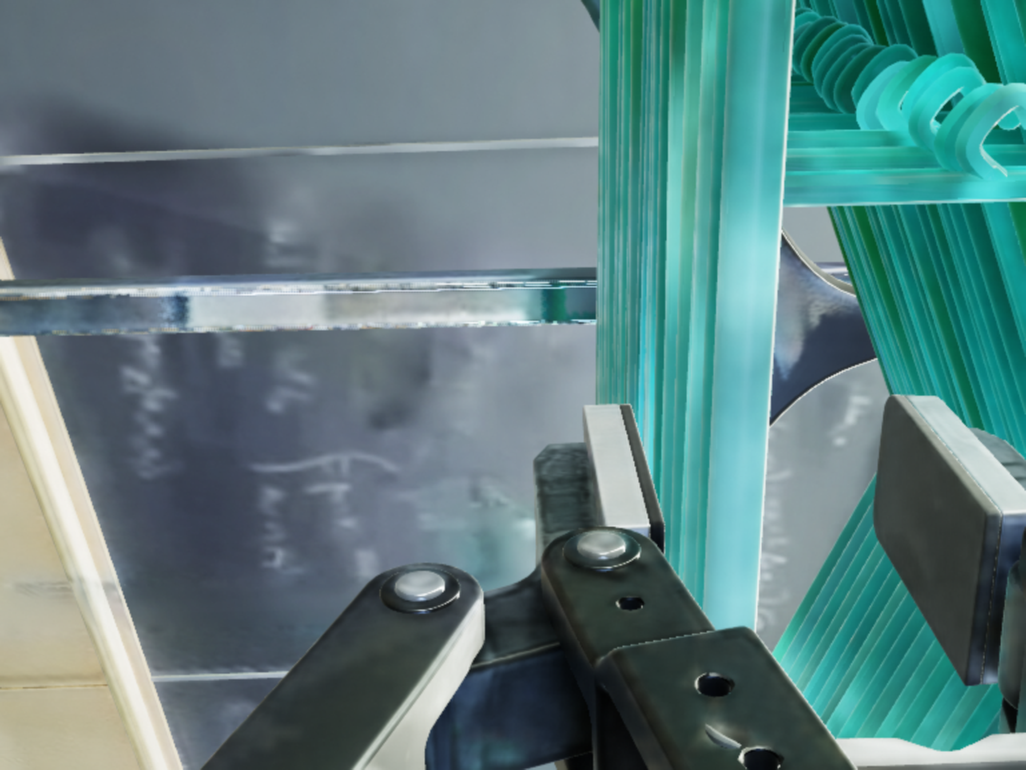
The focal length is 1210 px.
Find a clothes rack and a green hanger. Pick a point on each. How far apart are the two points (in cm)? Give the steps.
Clothes rack: pixel (357, 292), depth ≈ 62.5 cm
Green hanger: pixel (756, 133), depth ≈ 17.6 cm
Gap across the image ≈ 11.7 cm
Depth gap = 62.5 − 17.6 = 44.9 cm
Distance = √(gap across the image² + depth gap²) = √(11.7² + 44.9²) = 46.4 cm
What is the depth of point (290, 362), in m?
1.74
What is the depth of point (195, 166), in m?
1.54
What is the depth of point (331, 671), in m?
0.10
